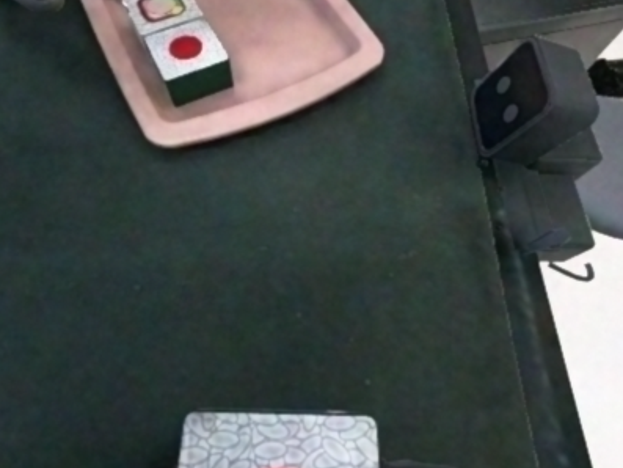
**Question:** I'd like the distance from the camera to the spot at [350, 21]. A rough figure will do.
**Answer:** about 0.23 m

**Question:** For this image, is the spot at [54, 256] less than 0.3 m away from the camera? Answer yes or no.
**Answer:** yes

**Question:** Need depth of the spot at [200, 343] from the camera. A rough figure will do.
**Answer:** about 0.17 m

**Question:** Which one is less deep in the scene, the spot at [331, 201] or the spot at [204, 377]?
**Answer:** the spot at [204, 377]

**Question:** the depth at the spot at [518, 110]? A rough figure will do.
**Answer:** about 0.18 m

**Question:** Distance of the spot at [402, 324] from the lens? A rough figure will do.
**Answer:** about 0.17 m

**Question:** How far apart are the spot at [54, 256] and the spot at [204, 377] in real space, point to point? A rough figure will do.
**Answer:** about 0.09 m

